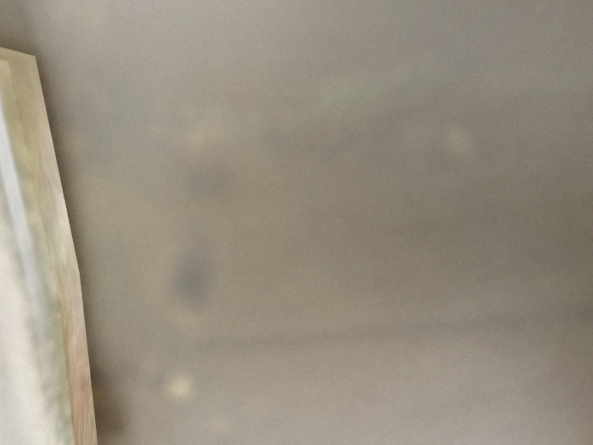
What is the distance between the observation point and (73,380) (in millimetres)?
128

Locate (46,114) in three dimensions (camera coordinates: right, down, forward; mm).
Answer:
(-34, -15, 132)

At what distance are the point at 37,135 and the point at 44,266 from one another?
1.8 cm

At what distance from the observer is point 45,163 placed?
12.7 cm

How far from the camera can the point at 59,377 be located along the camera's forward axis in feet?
0.403

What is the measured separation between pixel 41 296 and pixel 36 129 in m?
0.022

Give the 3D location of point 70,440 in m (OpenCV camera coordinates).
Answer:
(-0.030, 0.028, 0.125)

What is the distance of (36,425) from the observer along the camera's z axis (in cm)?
12.1

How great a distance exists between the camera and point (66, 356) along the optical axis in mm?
124

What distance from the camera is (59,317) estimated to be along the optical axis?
0.122 m

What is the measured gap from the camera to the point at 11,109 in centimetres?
11.6

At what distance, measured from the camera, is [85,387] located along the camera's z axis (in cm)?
13.6

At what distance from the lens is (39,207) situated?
12.0 cm

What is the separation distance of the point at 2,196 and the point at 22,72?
17 millimetres

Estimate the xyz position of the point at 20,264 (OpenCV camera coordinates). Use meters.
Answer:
(-0.034, 0.005, 0.117)
